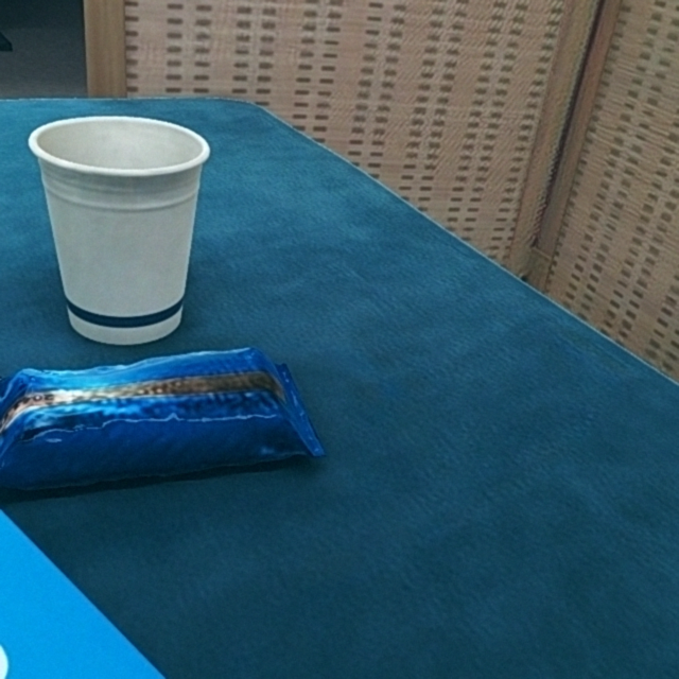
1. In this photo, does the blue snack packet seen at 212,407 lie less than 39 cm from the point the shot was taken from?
Yes
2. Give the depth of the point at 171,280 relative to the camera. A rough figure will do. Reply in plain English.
Approximately 34 cm.
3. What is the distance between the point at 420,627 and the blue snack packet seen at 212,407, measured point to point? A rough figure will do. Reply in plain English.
About 10 cm.
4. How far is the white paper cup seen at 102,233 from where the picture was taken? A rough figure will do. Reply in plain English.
The depth is 32 cm.
